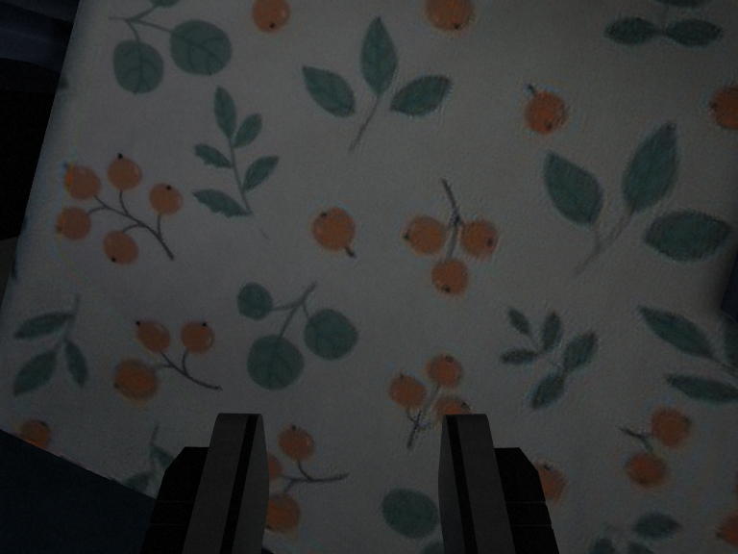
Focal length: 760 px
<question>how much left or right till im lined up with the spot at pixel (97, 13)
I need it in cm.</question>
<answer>Left 15.3 cm.</answer>
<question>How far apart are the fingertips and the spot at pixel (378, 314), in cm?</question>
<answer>32.9 cm.</answer>
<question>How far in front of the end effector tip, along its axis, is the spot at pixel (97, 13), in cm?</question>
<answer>36.0 cm.</answer>
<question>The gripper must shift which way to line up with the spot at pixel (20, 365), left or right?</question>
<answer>Left.</answer>
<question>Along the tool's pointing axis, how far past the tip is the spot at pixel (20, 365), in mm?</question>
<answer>282 mm.</answer>
